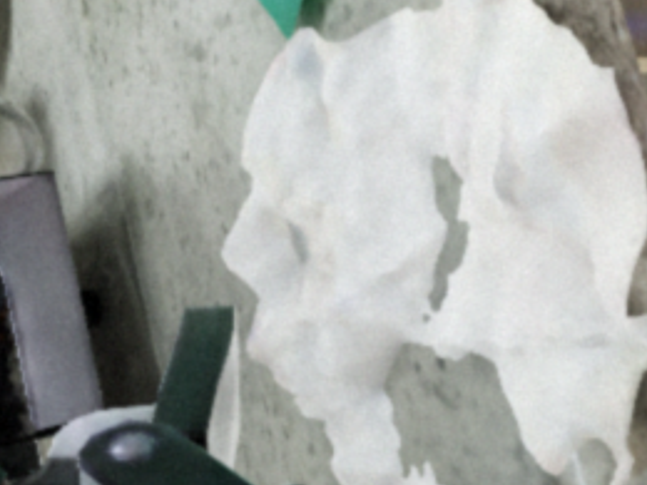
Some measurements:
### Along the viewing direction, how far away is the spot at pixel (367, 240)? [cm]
Around 22.6 cm.

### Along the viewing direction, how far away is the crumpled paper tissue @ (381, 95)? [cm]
Around 21.4 cm.

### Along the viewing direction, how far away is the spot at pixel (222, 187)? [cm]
Around 31.4 cm.

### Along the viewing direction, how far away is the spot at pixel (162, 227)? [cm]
Around 36.7 cm.

